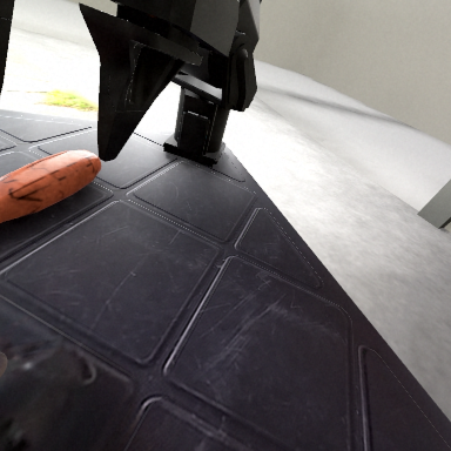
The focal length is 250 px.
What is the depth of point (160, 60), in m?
0.13
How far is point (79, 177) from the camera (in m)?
0.18
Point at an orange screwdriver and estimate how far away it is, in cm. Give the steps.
Pixel: (24, 188)
Opposite edges: (1, 176), (20, 217)
Size in the image = sqrt((20 - 1)^2 + (217 - 176)^2) = 45 px
Physical size ≈ 2.8 cm
Distance from the camera = focal length * physical size / size in the image = 250 * 2.8 / 45 = 15.6 cm
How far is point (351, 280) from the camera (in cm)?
125.2
